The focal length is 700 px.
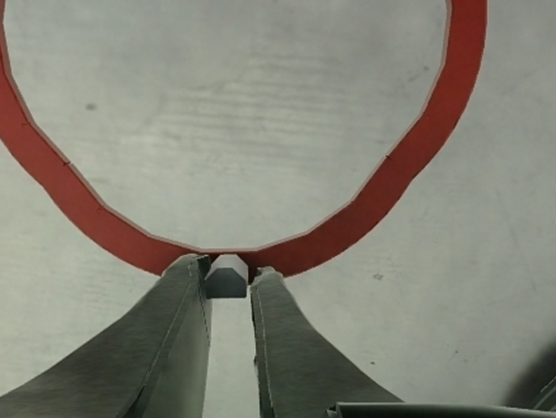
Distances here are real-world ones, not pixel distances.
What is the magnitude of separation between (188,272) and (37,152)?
4.7 cm

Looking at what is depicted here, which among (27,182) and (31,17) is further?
(27,182)

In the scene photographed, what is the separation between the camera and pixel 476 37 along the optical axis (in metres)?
0.149

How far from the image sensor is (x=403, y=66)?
0.794ft

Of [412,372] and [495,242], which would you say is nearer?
[495,242]

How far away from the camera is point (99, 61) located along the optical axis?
23.8 cm

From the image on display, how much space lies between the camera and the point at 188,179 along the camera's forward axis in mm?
257

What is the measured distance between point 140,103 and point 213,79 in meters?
0.027

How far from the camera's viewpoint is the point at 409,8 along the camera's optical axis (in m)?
0.234

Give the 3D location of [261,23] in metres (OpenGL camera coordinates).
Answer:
(-0.006, 0.062, -0.234)

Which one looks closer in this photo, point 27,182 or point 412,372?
point 27,182

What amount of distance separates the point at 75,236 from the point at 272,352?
18.7 centimetres

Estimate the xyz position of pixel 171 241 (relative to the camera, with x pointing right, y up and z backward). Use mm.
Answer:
(-24, -7, -155)

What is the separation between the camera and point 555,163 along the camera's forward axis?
0.258 m

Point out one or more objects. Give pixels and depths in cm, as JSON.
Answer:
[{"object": "lock ring", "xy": [37, 149], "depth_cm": 14.9}]

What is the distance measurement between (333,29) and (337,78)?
0.66 inches

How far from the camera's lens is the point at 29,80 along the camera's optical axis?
0.240 meters

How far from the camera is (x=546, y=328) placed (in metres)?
0.288
